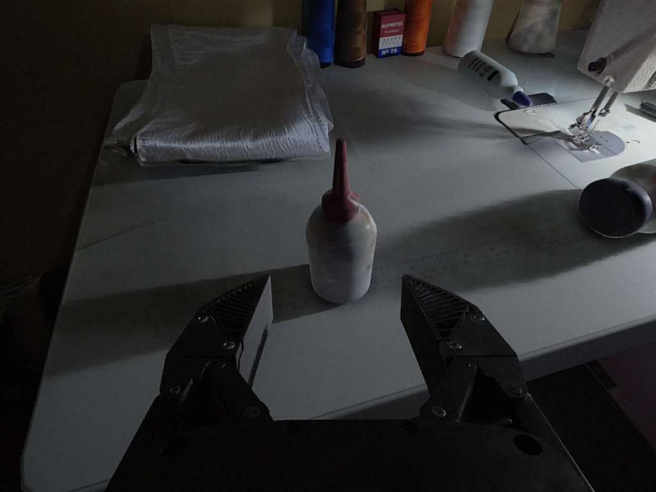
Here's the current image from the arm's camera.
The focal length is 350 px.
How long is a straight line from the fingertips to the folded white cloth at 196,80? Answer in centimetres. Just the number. 36.3
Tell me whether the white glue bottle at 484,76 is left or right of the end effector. right
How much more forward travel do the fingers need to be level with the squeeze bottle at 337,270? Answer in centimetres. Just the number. 3.3
